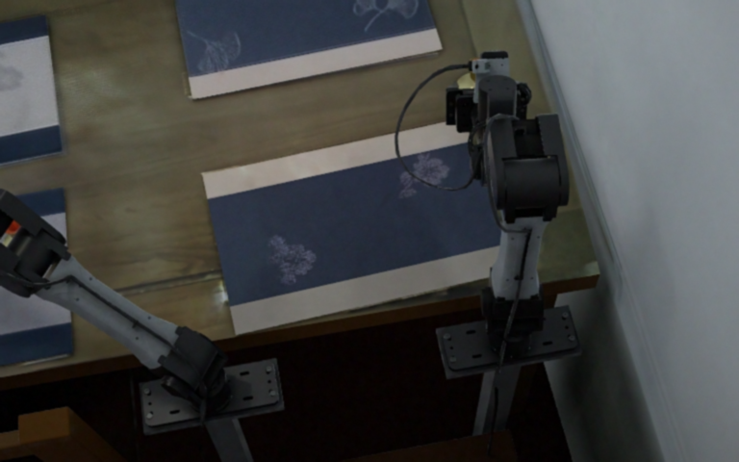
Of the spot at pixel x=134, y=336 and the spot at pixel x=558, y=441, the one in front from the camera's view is the spot at pixel x=134, y=336.
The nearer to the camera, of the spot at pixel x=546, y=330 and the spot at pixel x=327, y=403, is the spot at pixel x=546, y=330.
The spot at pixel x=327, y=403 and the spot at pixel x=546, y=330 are eighty-eight centimetres apart.
